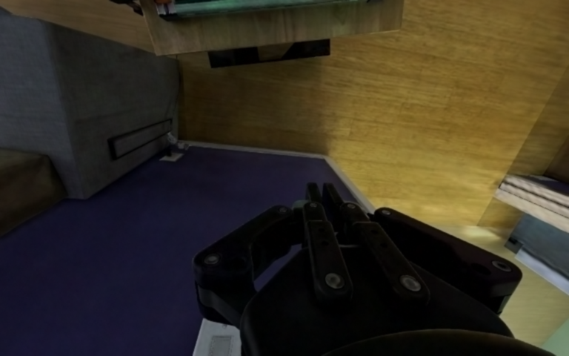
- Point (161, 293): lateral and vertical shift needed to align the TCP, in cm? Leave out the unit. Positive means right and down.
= -26.2, +27.7
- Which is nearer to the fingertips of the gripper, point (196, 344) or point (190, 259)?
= point (196, 344)
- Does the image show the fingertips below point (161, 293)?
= no
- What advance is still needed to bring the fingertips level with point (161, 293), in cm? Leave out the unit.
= 14.0
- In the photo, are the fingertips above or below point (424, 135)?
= below
